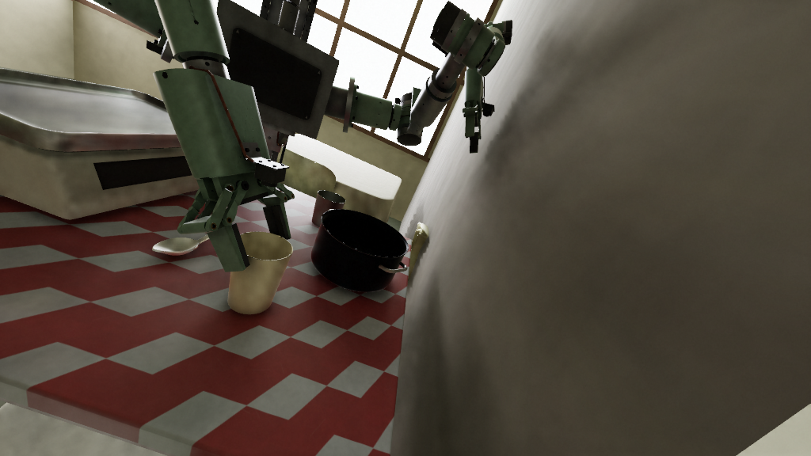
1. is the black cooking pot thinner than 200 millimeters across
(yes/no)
Yes
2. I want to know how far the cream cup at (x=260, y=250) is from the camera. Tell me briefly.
Approximately 352 millimeters.
